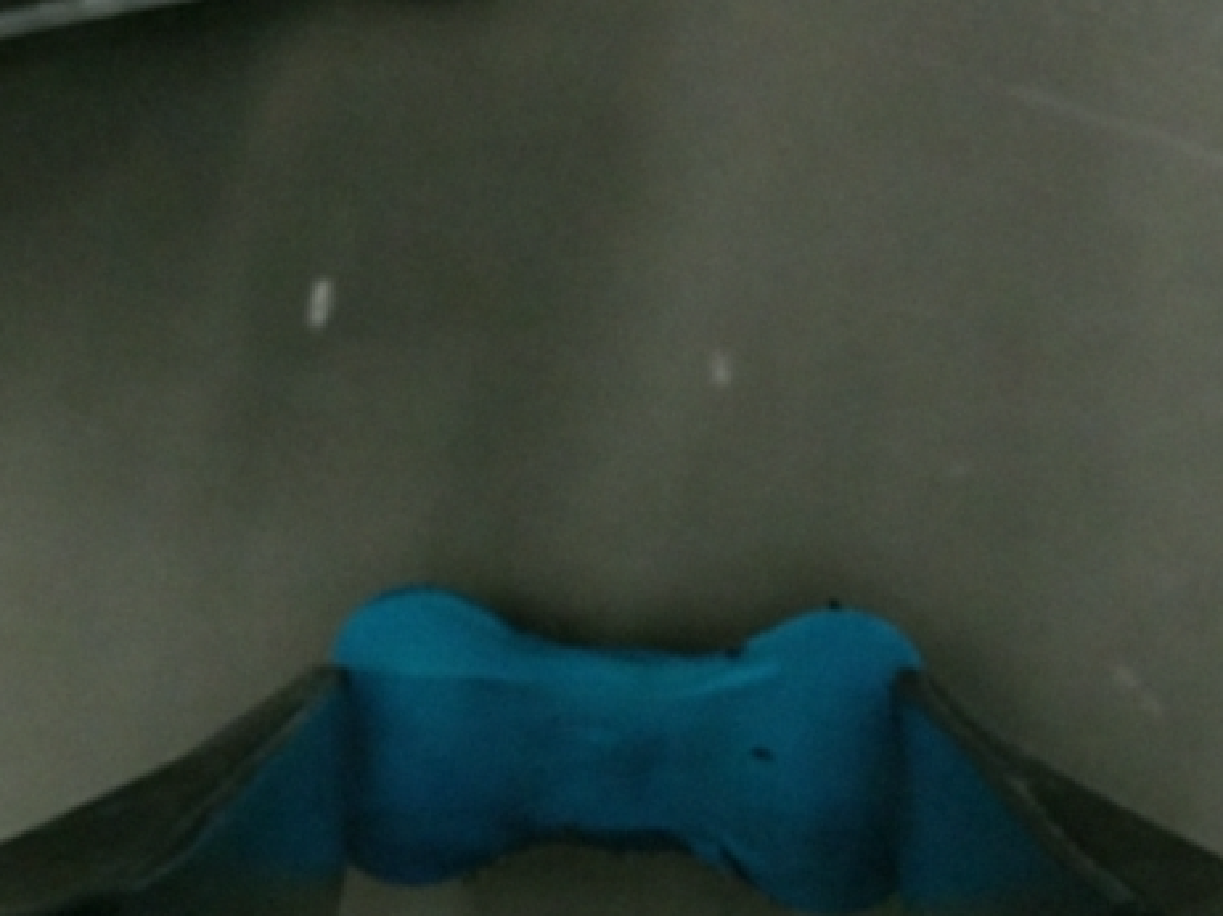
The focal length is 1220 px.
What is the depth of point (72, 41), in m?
0.185
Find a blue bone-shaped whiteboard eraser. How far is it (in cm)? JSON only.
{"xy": [803, 777], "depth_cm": 14.2}
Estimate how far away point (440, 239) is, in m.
0.180
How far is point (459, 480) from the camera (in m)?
0.174
